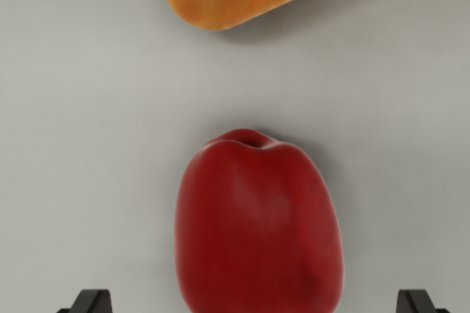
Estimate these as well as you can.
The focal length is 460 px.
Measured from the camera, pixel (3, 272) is 208 mm away.
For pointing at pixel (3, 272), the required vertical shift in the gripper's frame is down.
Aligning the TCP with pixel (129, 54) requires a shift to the left.
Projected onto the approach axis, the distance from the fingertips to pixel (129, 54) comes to 61 mm.
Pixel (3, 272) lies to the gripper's left.
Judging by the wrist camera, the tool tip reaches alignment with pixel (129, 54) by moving up.
